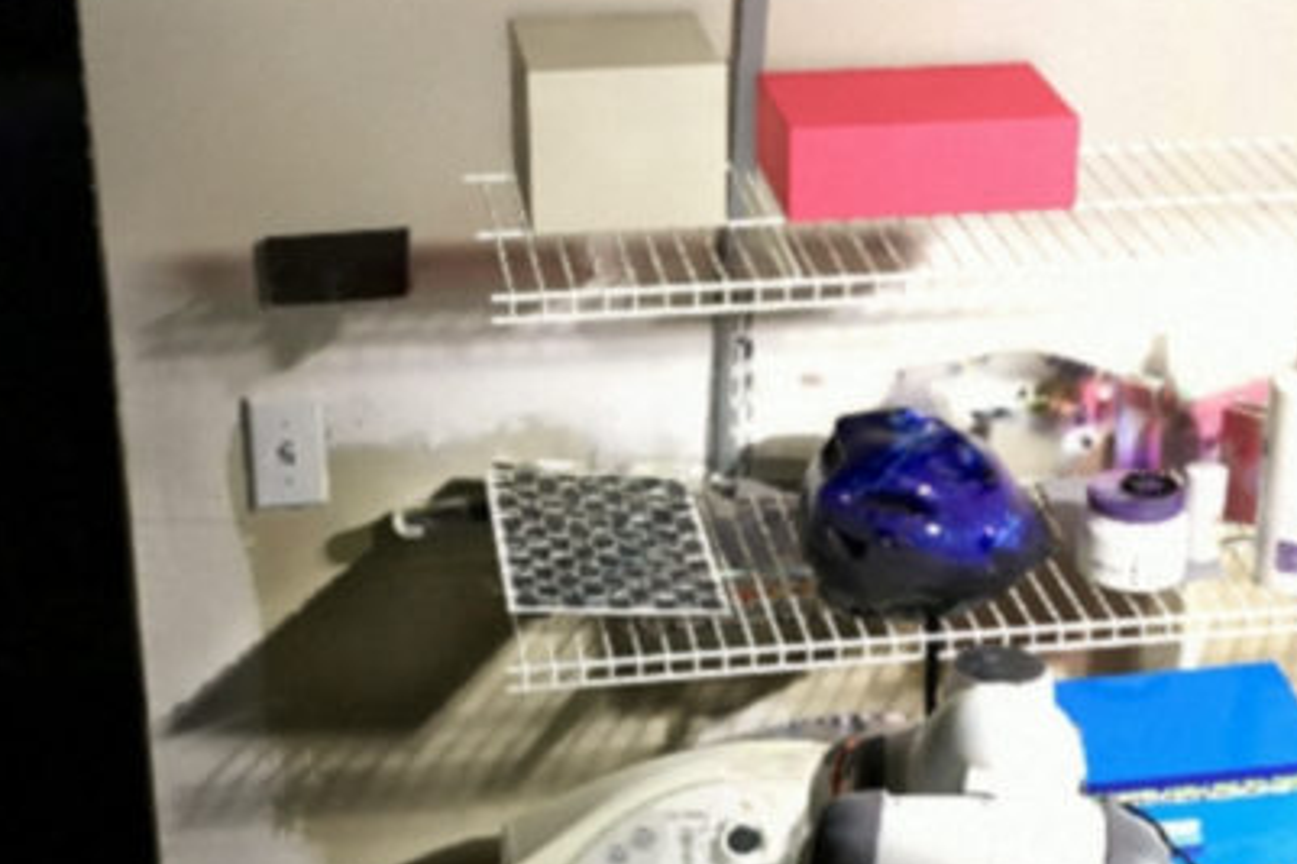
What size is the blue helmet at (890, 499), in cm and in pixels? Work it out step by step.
Actual size ~ 22.4 cm
Edge pixels: (834, 420), (969, 611)
Size in the image = sqrt((969 - 834)**2 + (611 - 420)**2) = 234 px
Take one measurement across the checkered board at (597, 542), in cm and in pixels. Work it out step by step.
Actual size ~ 19.5 cm
Edge pixels: (498, 544), (707, 540)
Size in the image = sqrt((707 - 498)**2 + (544 - 540)**2) = 209 px
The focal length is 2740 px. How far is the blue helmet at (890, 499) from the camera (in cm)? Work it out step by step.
Depth = focal length * actual size / size in the image = 2740 * 22.4 / 234 = 262.3 cm
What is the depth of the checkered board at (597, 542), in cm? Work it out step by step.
Depth = focal length * actual size / size in the image = 2740 * 19.5 / 209 = 255.6 cm
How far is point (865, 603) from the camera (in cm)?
245.4
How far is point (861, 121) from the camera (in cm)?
238.5
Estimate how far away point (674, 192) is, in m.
2.37
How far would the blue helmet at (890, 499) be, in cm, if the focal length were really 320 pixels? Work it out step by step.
Depth = focal length * actual size / size in the image = 320 * 22.4 / 234 = 30.6 cm
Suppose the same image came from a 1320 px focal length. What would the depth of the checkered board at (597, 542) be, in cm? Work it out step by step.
Depth = focal length * actual size / size in the image = 1320 * 19.5 / 209 = 123.2 cm
